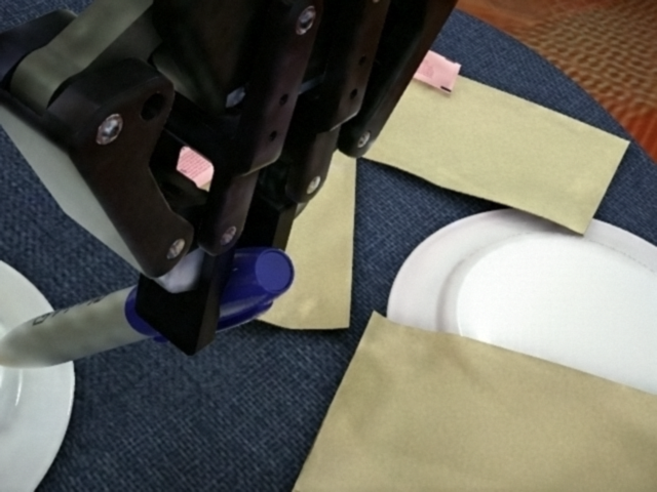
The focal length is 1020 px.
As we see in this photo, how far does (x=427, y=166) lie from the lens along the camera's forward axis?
0.593m

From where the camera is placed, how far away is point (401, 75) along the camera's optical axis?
25.8 centimetres

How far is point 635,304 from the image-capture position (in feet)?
1.734

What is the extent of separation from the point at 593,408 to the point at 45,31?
14.13 inches

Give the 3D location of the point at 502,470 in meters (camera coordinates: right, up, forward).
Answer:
(0.076, -0.099, 0.449)

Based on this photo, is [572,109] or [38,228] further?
[572,109]

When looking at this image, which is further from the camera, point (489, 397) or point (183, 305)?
point (489, 397)

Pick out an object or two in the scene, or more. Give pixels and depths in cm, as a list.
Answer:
- beige paper (499, 164): 60.4 cm
- marker (41, 337): 31.1 cm

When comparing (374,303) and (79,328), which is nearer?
(79,328)

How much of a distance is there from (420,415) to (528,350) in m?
0.070

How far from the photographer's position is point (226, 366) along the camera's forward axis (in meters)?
0.484

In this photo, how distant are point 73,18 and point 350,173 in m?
0.399

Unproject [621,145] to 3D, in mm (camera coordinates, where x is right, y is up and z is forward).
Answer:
(180, 62, 630)

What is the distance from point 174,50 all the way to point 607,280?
0.395m

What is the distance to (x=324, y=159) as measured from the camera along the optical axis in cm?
25.0

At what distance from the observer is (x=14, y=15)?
2.113ft

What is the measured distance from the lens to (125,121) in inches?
6.87

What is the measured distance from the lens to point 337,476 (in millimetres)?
442
